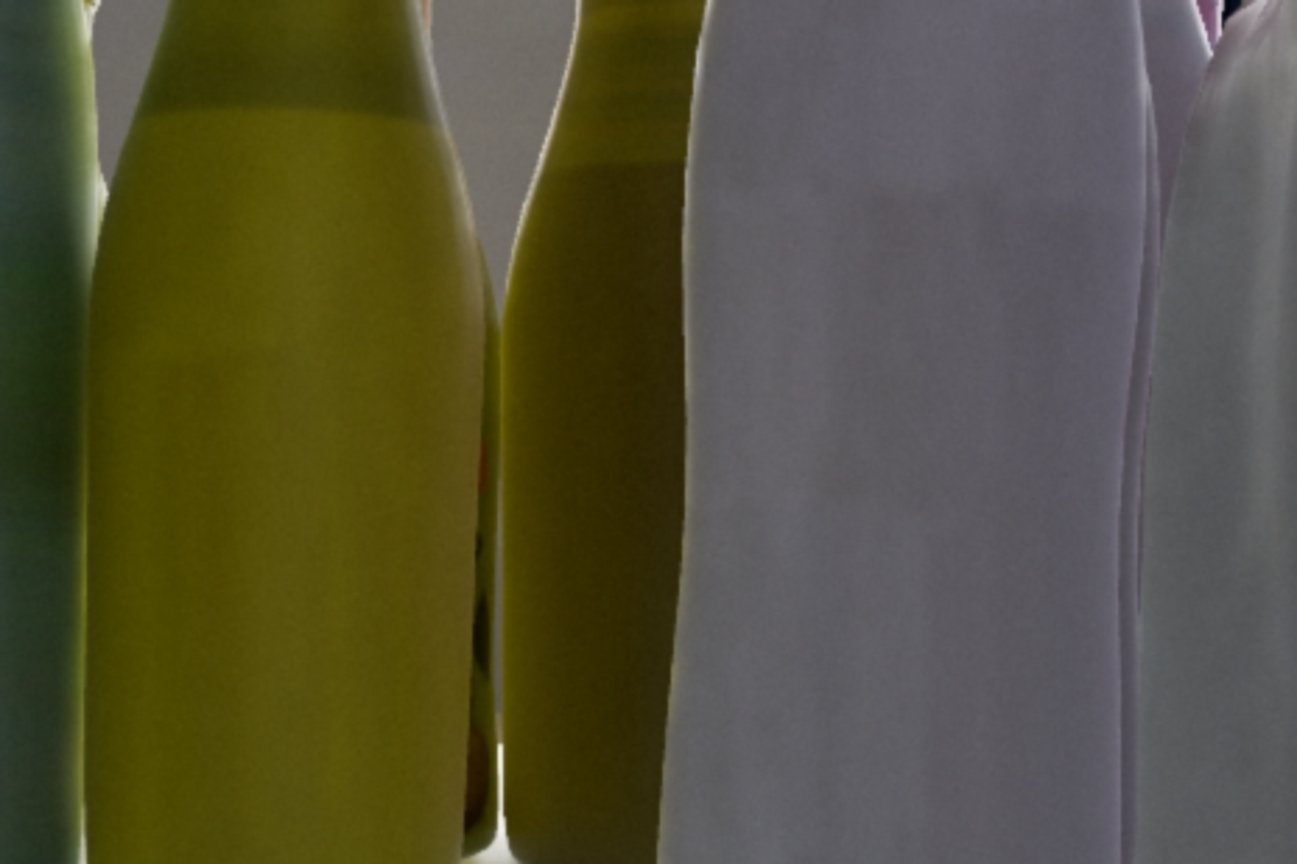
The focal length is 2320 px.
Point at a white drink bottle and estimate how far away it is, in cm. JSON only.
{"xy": [828, 440], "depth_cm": 27.7}
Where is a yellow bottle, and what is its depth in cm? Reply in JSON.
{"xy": [297, 412], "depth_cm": 36.2}
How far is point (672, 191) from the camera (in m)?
0.416
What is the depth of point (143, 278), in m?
0.368
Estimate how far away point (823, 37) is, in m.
0.275
